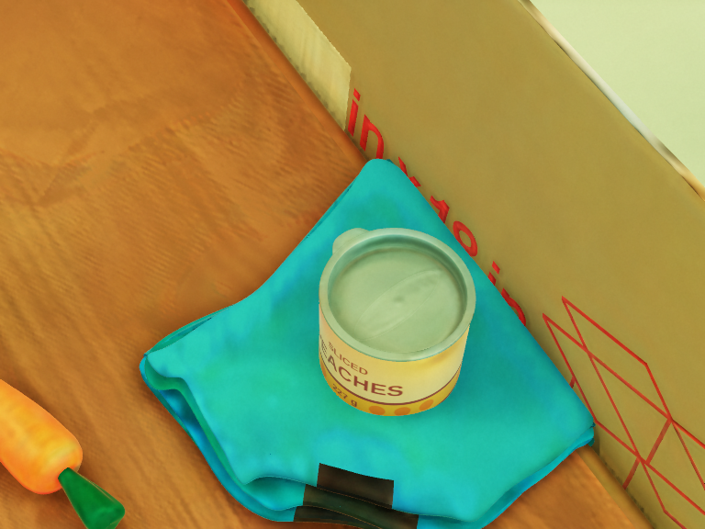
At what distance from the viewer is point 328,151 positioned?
2.552 feet

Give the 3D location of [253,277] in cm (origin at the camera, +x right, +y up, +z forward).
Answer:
(-4.5, -0.6, 73.7)

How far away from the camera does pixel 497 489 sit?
0.669 m

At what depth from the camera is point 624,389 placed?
660 mm

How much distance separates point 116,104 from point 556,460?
281 mm

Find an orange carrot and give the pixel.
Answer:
(54, 459)

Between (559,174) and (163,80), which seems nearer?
(559,174)

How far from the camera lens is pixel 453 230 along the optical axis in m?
0.737

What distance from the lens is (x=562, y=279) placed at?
0.670m

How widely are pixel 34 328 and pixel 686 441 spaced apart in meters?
0.289

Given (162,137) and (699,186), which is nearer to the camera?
(699,186)

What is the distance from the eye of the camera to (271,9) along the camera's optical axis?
32.27 inches

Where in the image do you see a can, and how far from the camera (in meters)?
[410, 389], 0.659 meters

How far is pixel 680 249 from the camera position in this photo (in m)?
0.588

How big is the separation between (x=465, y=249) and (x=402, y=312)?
8.6cm

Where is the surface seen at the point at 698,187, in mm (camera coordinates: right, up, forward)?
(122, 27, 568)

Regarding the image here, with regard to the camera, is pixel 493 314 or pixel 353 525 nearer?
pixel 353 525

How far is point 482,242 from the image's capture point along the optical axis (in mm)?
718

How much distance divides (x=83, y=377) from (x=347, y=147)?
0.568 feet
